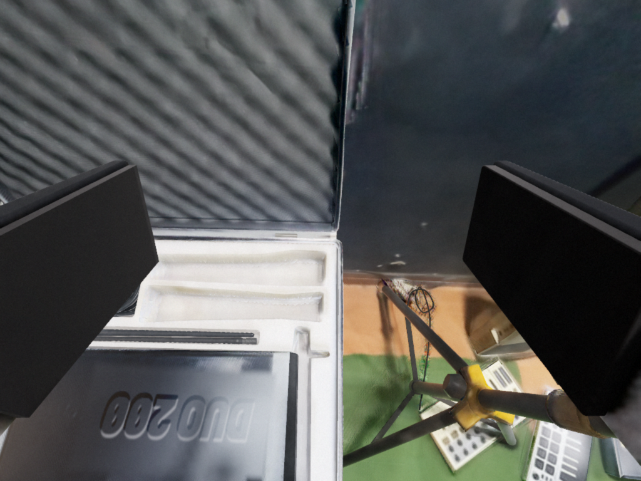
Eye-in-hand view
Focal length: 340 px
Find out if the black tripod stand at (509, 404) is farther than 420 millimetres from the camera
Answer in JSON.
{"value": true}
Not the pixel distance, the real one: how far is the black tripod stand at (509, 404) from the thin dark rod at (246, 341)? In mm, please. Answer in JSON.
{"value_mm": 448}
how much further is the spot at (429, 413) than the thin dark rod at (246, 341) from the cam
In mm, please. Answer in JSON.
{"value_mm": 702}
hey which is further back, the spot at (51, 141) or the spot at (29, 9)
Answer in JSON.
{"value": "spot at (51, 141)"}
